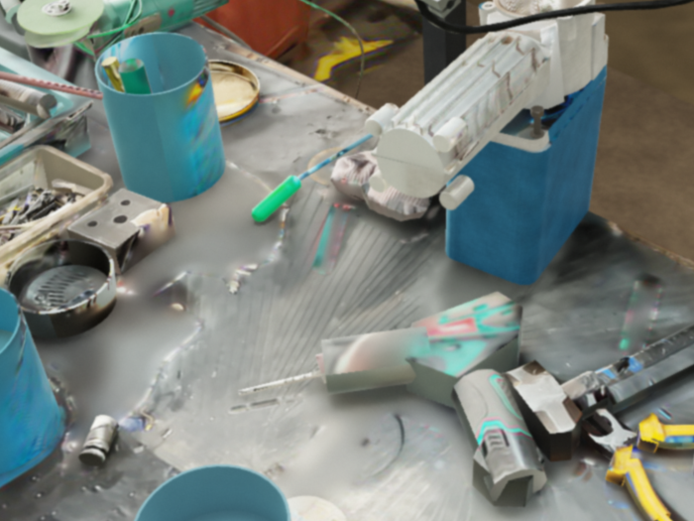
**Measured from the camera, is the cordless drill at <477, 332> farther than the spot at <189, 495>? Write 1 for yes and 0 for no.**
1

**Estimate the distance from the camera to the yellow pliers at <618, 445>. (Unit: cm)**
96.3 cm

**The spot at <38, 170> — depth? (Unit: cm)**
125.1 cm

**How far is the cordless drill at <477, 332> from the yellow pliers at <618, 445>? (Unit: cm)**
14.9 cm

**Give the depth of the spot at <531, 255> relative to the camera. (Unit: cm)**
109.6 cm

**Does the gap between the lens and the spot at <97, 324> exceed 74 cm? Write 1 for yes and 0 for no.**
1

